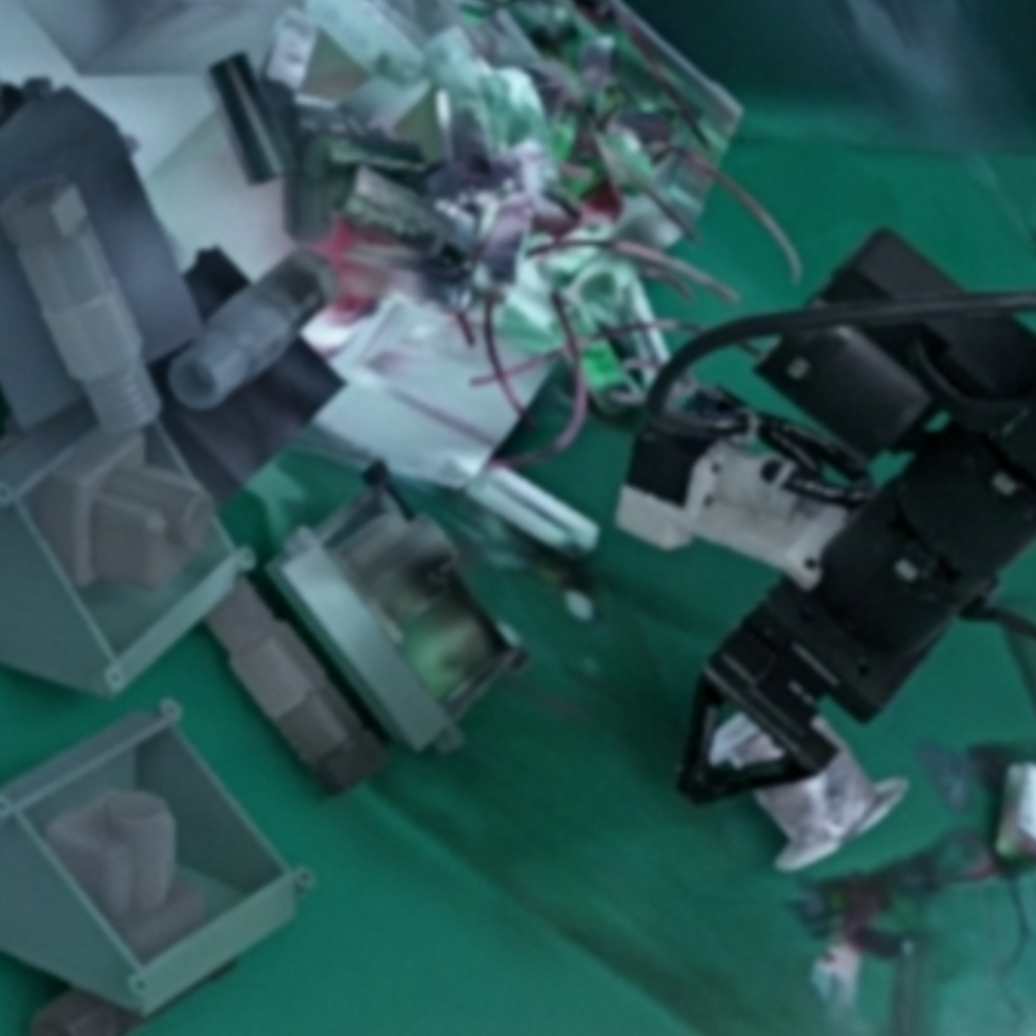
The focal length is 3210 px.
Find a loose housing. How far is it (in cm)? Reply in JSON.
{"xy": [111, 914], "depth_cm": 108.1}
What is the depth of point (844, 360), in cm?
121.2
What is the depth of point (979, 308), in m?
1.120
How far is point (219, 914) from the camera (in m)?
1.125
